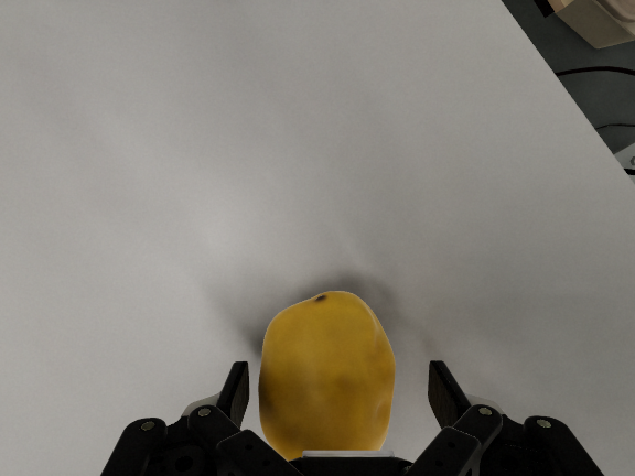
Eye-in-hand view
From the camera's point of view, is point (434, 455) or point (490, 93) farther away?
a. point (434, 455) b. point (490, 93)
b
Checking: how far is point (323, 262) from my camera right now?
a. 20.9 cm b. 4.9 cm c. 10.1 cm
a
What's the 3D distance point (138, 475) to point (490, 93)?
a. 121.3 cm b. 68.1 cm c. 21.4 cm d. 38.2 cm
c
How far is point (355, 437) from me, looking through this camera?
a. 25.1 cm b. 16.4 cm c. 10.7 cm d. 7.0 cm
b
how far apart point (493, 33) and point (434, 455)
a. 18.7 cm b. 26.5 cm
a
